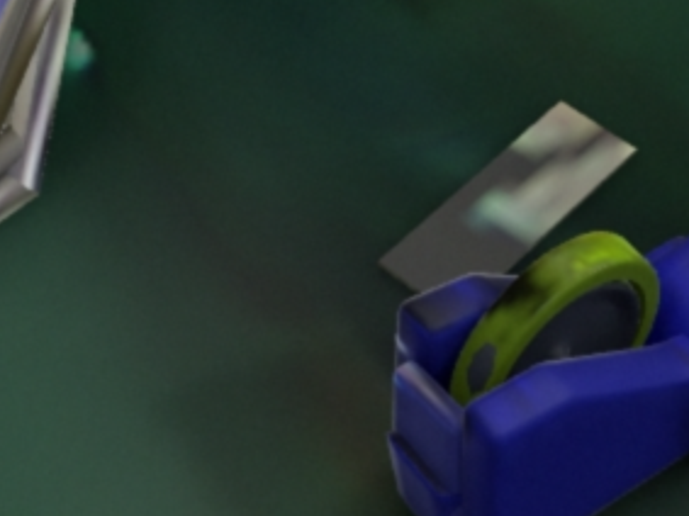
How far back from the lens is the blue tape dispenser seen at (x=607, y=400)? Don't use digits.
eight hundred seventy-two millimetres
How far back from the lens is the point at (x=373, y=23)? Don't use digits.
one thousand one hundred fifty-three millimetres
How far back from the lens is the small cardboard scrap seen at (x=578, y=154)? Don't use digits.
one thousand seventy-six millimetres
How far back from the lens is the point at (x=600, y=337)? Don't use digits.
nine hundred fourteen millimetres
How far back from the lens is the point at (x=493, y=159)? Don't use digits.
one thousand eighty-two millimetres
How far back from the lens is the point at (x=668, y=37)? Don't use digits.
one thousand one hundred thirty-four millimetres
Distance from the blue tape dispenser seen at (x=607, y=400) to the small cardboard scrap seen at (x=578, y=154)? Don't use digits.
two hundred thirty-two millimetres
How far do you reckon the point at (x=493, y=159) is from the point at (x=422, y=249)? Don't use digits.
seventy-two millimetres
